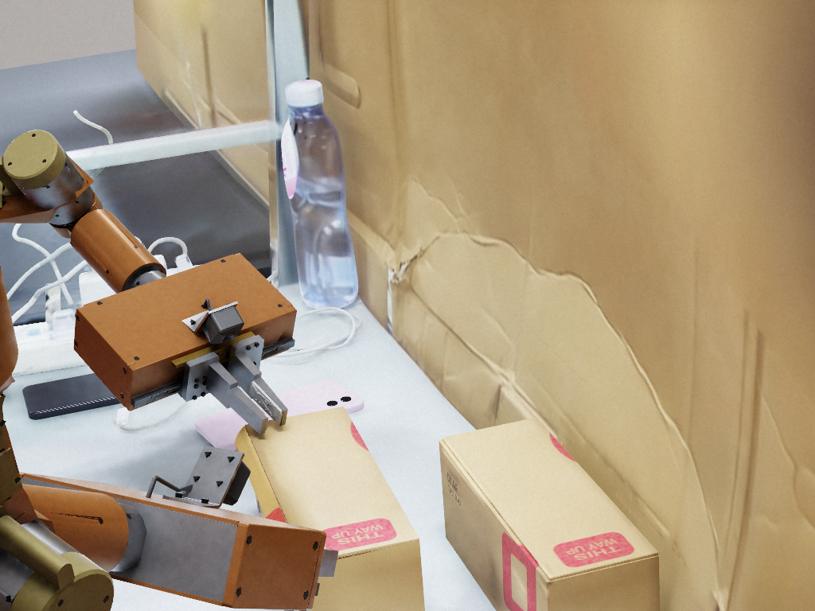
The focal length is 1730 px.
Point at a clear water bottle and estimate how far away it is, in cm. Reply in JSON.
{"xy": [314, 169], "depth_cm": 170.2}
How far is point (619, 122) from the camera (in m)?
1.178
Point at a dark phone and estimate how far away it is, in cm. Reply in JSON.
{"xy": [70, 398], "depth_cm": 160.5}
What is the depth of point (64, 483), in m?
0.937
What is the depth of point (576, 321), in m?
1.301
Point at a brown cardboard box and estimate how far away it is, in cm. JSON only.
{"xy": [511, 550], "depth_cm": 117.7}
